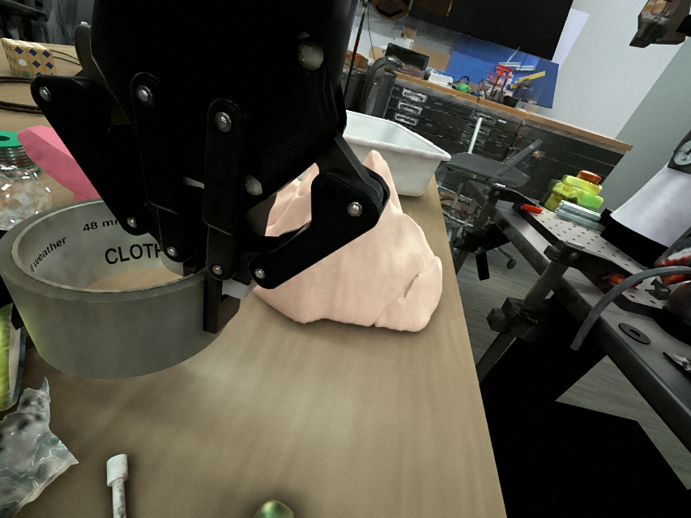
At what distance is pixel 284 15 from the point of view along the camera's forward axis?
2.60 inches

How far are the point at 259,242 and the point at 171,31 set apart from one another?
0.07 m

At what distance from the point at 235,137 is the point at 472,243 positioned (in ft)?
1.80

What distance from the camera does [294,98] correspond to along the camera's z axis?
0.08 meters

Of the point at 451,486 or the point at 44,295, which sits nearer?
the point at 44,295

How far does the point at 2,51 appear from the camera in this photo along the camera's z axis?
28.17 inches

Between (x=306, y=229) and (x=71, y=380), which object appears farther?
(x=71, y=380)

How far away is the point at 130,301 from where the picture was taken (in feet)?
0.36

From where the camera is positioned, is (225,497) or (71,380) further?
(71,380)

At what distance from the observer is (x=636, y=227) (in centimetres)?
40.7

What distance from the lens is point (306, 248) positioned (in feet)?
0.34

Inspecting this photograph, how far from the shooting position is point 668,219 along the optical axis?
382mm

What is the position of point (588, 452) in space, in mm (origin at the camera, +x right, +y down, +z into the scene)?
(687, 544, 821)

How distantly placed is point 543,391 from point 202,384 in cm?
57.3

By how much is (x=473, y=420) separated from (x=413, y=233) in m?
0.16

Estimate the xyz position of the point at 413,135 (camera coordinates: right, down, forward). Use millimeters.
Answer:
(156, -280, 668)

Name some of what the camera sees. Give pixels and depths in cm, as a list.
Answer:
- grey chair [456,163]: 185.5 cm
- grey tape roll [162,320]: 12.3 cm

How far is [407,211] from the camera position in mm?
544
